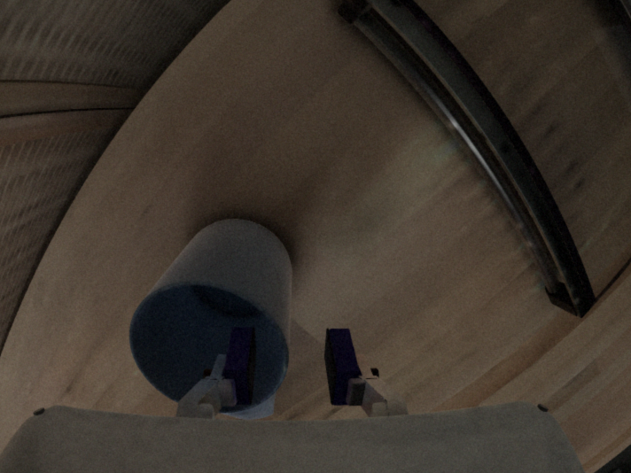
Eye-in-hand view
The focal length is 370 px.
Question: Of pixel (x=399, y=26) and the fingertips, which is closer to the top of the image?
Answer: Pixel (x=399, y=26) is nearer the top of the image than the fingertips.

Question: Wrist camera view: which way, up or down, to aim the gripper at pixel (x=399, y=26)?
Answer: It has to go up to point at pixel (x=399, y=26).

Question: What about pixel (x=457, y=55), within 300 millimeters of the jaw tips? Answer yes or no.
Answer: yes

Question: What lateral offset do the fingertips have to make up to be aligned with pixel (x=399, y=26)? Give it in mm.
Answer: Roughly 54 millimeters right.

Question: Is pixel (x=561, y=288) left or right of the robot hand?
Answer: For pixel (x=561, y=288), it's right.

